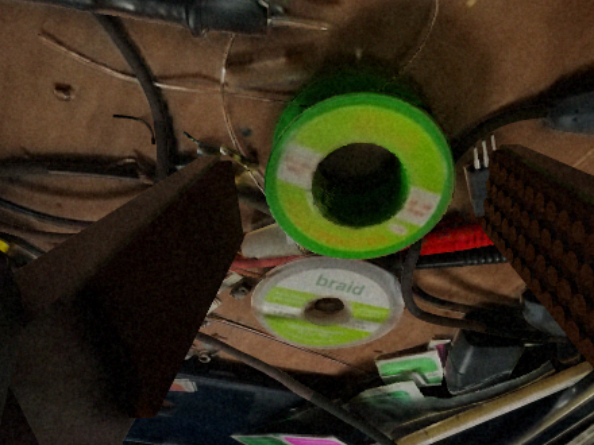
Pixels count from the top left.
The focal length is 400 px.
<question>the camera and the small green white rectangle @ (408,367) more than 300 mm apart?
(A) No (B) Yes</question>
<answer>(A) No</answer>
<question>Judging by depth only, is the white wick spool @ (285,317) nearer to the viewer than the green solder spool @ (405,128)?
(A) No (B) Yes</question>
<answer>(A) No</answer>
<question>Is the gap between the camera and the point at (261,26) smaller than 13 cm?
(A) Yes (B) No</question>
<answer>(A) Yes</answer>
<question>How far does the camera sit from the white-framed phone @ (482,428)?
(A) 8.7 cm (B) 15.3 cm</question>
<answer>(B) 15.3 cm</answer>
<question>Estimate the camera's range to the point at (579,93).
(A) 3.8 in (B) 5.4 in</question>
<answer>(A) 3.8 in</answer>
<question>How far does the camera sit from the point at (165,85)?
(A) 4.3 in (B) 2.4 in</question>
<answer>(A) 4.3 in</answer>
